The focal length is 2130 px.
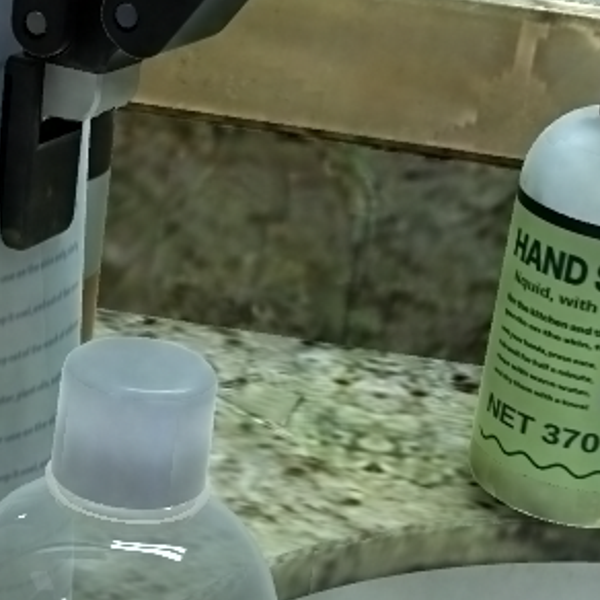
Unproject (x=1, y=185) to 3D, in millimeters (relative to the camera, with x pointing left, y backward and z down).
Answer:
(57, -405, -22)

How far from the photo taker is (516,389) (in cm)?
67.3

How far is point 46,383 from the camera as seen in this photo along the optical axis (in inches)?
16.83

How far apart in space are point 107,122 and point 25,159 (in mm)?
166

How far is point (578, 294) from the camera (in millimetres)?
652

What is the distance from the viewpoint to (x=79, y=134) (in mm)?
418

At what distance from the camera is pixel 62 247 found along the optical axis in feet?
1.41

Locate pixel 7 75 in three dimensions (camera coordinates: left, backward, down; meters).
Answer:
(0.055, -0.398, -0.042)

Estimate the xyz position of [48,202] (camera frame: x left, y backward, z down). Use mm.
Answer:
(49, -413, -19)

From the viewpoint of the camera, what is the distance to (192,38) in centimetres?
39.1

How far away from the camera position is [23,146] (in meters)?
0.40

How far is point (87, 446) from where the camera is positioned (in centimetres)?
34.2

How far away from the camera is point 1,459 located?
1.378 ft
